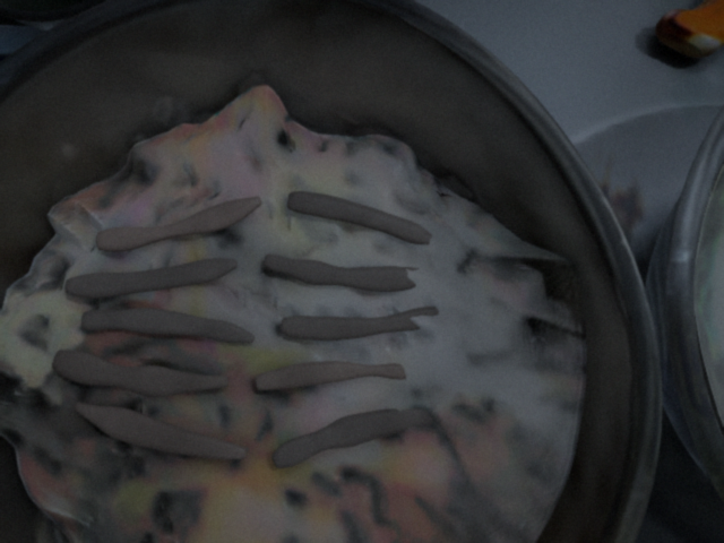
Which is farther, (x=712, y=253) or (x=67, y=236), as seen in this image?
(x=67, y=236)

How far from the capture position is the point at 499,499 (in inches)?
10.57

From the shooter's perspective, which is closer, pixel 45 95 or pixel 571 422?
pixel 571 422

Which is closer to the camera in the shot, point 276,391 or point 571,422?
point 571,422

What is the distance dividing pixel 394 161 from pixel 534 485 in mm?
182

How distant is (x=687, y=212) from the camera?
24.1 cm

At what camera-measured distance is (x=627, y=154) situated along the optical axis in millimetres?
385

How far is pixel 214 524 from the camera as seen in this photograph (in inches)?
11.79

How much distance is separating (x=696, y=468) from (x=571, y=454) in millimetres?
152

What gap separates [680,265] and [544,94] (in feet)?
0.650

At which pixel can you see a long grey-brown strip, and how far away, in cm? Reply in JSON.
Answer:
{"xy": [353, 324], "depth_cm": 30.9}

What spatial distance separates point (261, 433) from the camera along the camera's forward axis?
0.308 metres

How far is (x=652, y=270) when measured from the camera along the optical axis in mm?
324

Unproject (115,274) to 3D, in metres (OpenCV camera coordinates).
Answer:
(-0.132, 0.002, 0.310)

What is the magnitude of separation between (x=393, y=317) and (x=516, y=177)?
0.316ft

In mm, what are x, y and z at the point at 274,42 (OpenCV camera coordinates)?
(-47, -124, 311)

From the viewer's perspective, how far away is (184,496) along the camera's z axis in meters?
0.300

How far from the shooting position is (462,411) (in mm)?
296
